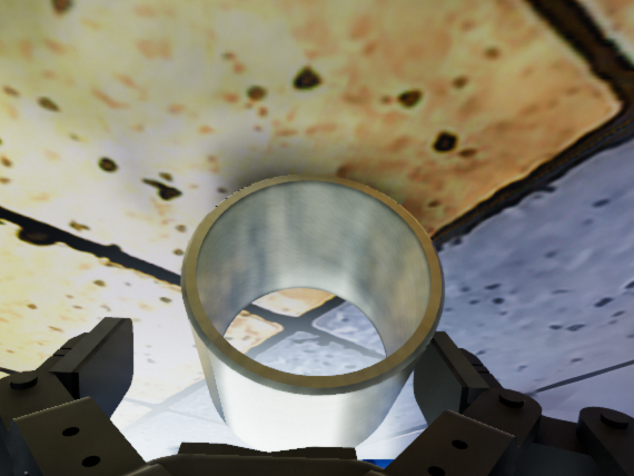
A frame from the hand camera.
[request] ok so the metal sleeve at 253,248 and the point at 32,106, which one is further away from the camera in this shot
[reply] The metal sleeve at 253,248 is deeper.
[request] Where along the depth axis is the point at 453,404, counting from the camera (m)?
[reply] 0.115 m.
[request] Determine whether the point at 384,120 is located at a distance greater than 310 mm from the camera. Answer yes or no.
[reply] No.
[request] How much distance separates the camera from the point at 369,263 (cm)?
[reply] Maybe 16.6 cm.
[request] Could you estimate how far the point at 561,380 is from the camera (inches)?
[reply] Roughly 10.7 in.
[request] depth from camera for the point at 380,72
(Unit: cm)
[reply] 12.1 cm, roughly.
